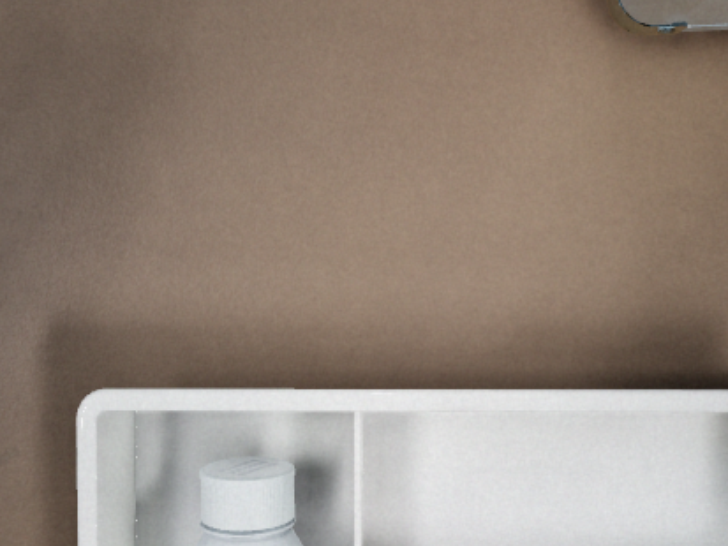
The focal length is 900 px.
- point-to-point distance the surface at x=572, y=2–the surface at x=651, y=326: 114 mm
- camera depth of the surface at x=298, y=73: 311 mm
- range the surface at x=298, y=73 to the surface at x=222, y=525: 152 mm
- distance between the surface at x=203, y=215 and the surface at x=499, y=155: 104 mm
